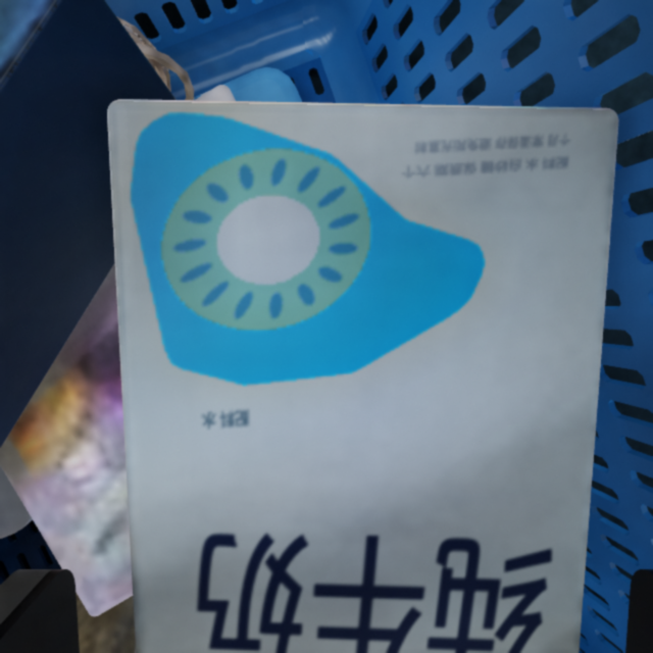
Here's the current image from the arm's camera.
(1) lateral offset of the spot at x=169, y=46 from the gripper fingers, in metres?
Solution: left 0.047
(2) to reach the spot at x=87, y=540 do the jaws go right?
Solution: no
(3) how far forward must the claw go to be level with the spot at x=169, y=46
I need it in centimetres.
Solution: 7.0
